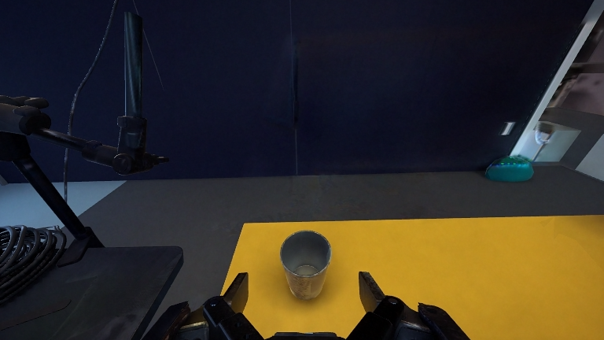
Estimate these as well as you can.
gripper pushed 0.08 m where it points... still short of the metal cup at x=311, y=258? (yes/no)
Yes

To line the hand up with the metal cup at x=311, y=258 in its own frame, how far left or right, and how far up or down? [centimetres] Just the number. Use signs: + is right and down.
(+1.2, +3.5)

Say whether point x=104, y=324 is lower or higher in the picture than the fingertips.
Lower

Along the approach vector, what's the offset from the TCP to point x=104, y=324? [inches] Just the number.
3.0

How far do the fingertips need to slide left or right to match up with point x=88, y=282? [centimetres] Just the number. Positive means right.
-31.9

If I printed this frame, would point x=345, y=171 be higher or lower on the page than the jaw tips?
Higher

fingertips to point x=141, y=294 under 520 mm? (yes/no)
Yes

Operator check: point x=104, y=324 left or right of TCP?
left

